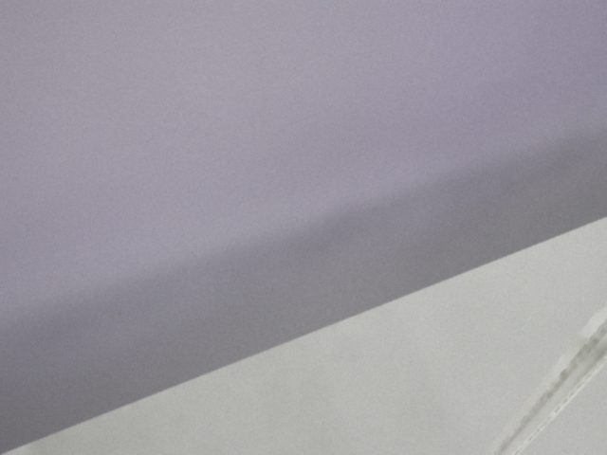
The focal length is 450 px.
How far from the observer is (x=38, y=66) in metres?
0.078

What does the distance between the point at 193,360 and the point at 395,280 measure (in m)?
0.081

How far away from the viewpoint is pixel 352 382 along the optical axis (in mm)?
884

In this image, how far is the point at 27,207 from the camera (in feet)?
0.312

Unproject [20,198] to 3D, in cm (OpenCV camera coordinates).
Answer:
(-5.8, -0.6, 9.3)

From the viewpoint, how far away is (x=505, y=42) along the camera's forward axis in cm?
11.8

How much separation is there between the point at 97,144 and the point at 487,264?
1103mm

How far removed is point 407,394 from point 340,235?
31.82 inches

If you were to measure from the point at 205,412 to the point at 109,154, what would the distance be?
2.783ft

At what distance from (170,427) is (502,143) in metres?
0.847

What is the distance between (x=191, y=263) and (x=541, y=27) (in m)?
0.113

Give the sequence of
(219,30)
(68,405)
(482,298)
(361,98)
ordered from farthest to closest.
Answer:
(482,298)
(68,405)
(361,98)
(219,30)

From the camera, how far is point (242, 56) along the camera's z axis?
9.2cm

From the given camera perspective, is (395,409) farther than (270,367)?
No

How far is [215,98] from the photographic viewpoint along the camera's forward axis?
0.096 metres

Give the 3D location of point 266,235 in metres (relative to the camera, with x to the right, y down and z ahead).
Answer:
(-0.010, 0.002, 0.131)

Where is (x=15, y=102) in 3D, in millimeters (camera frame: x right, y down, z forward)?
(-51, -22, 81)

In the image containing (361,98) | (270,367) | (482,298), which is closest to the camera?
(361,98)

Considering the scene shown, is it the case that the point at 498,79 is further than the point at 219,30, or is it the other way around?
the point at 498,79

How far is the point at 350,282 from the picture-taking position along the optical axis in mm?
165

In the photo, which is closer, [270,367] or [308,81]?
[308,81]

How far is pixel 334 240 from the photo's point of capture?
0.475 ft

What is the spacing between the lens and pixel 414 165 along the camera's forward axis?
136mm
